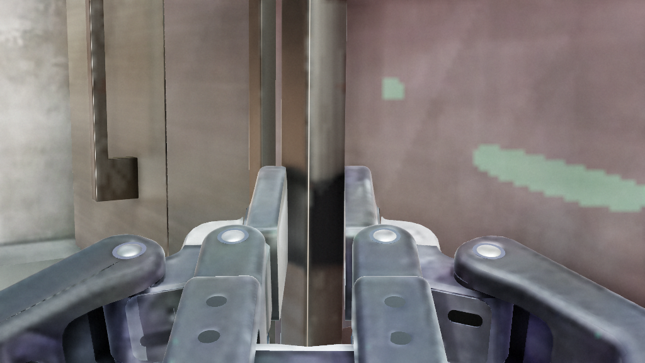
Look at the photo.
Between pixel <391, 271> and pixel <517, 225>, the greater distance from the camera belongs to pixel <517, 225>.
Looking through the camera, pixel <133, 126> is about 0.60m away.
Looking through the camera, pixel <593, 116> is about 0.14m away.
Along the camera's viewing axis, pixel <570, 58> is 0.15m out.
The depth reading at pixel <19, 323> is 0.11m.
